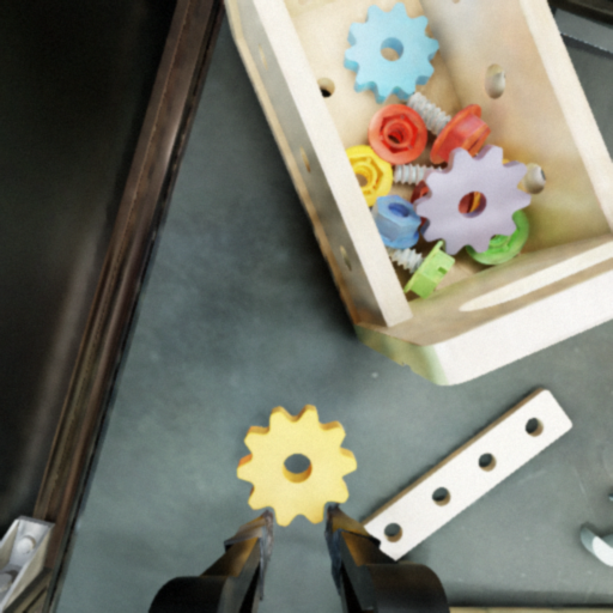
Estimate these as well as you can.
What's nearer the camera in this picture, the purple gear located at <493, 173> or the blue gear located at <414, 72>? the purple gear
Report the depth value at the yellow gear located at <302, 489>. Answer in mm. around 159mm
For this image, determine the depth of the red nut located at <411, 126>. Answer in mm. around 197mm
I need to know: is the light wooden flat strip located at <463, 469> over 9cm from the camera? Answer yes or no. yes
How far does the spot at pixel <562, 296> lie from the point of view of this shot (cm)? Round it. around 9cm
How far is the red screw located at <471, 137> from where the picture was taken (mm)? around 178mm
